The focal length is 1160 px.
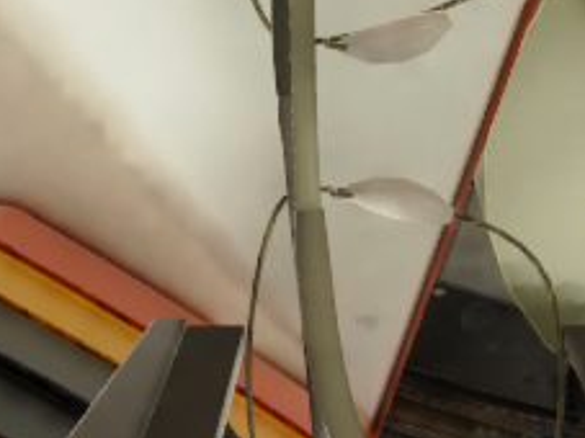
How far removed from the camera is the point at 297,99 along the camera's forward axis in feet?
0.372

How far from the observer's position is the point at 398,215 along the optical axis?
0.139 m

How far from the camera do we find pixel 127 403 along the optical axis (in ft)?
0.418

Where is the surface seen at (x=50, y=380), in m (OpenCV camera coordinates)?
(-0.081, 0.054, 0.392)

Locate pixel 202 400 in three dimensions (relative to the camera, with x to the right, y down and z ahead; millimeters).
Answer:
(-10, 20, 130)

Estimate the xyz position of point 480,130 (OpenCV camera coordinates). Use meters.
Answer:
(0.076, -0.036, 0.466)

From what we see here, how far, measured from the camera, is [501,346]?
136.4 cm

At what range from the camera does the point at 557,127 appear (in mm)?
1018

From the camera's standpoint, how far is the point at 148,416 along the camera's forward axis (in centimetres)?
12.5

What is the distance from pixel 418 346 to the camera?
136.8cm

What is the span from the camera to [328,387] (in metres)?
0.115

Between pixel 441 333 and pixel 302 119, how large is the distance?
126.8cm

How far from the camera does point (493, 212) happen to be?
105.3 centimetres
